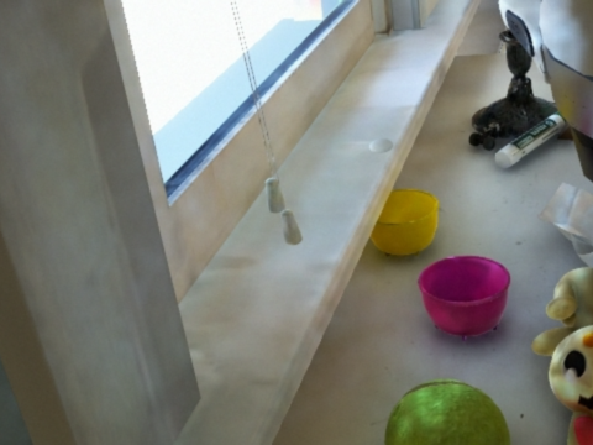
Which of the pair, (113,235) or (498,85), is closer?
(113,235)

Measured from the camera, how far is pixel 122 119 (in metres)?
0.354

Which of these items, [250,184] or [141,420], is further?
[250,184]

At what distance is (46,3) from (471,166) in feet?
1.813

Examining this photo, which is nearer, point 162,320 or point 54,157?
point 54,157

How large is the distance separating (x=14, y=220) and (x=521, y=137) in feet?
1.930

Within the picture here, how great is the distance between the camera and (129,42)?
45.2 centimetres

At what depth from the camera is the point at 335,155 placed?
679mm

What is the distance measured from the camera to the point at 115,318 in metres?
0.353

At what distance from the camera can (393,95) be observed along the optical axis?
777mm

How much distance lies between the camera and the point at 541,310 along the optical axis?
22.80 inches

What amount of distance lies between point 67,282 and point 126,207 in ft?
0.167

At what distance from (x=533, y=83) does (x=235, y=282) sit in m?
0.558

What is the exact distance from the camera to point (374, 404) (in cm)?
52.0

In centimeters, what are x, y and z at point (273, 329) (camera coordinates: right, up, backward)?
(-1.3, -6.0, -47.8)

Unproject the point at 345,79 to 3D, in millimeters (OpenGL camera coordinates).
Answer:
(48, 141, -837)

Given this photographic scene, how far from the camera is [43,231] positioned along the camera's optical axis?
305 millimetres

